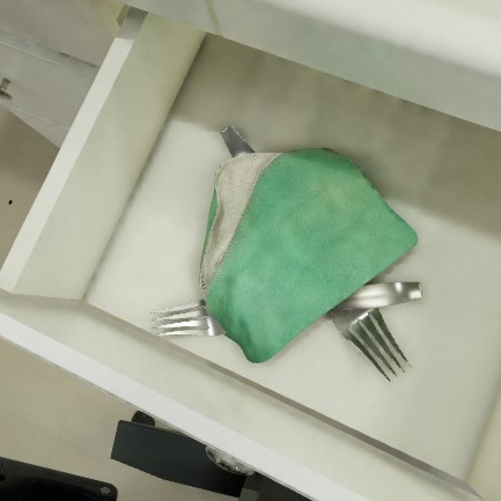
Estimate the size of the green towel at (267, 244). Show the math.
True size ≈ 13.9 cm
Edge pixels: (202, 295), (363, 170)
Size in the image = √((363 − 202)² + (295 − 170)²) = 204 px
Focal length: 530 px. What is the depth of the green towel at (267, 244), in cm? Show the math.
Distance = focal length × true size ÷ size in the image = 530 × 13.9 ÷ 204 = 36.1 cm
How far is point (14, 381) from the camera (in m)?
1.134
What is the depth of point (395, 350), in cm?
35.4
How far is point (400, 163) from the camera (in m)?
0.378
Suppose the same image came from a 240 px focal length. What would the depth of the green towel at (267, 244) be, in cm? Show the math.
Distance = focal length × true size ÷ size in the image = 240 × 13.9 ÷ 204 = 16.4 cm
